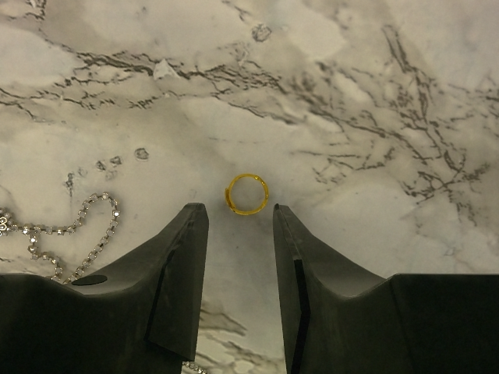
Measured at the fingertips, my distance to the gold ring at pixel [264, 185] is 22 mm.
The separation between the fingertips and the spot at [291, 94] measures 51 mm.
To be in line with the spot at [108, 26], the fingertips should slide 53 mm to the left.
